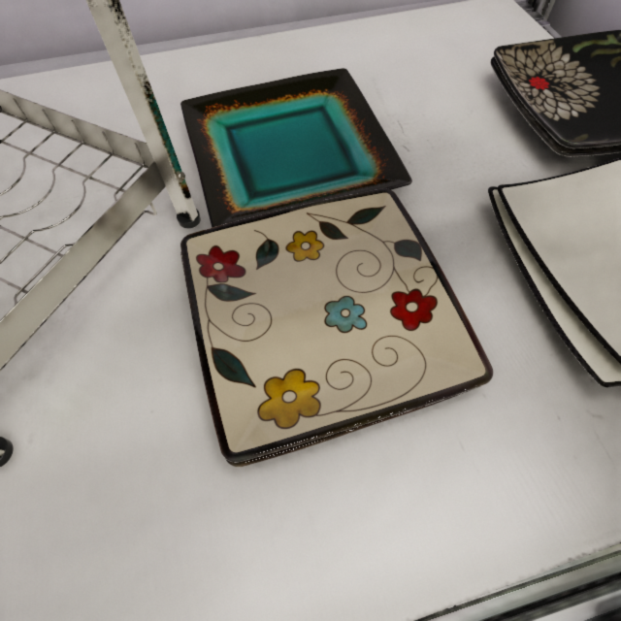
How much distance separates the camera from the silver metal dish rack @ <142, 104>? ~320 mm
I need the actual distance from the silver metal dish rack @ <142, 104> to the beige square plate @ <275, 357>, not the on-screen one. ~218 mm
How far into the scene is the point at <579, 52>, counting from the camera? ~543 mm
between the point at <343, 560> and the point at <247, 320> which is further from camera the point at <247, 320>
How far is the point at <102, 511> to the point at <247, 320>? ~176 mm
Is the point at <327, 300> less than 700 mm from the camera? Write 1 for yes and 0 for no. 1
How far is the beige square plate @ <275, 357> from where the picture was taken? ~345 mm
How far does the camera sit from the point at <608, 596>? ~278 mm
